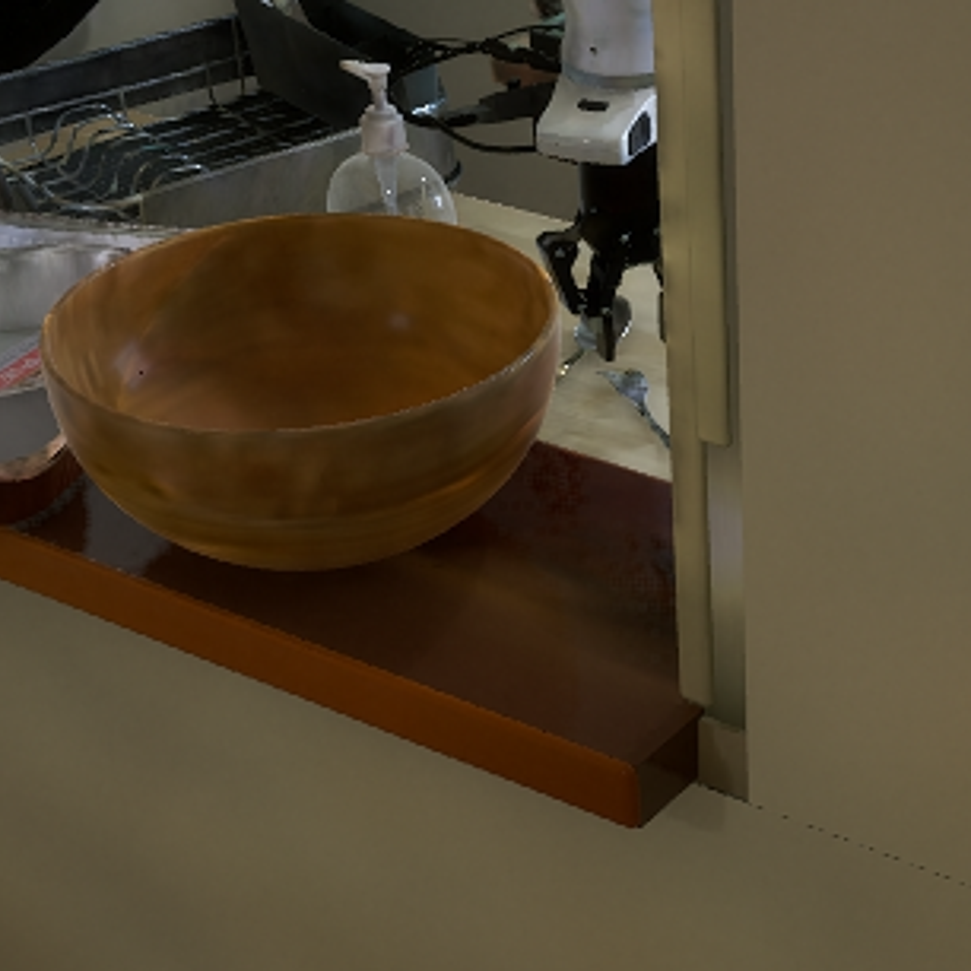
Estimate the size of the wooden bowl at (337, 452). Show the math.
Actual size ≈ 26.1 cm
Edge pixels: (47, 391), (552, 391)
Size in pixels = 552 − 47 = 505 px
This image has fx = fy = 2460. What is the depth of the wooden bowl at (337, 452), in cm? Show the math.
Depth = focal length × actual size / size in pixels = 2460 × 26.1 / 505 = 127.1 cm
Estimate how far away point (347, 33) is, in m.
2.15
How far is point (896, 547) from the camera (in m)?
1.10
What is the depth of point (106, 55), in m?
2.18
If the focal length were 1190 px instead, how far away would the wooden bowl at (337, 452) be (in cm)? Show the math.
Depth = focal length × actual size / size in pixels = 1190 × 26.1 / 505 = 61.5 cm
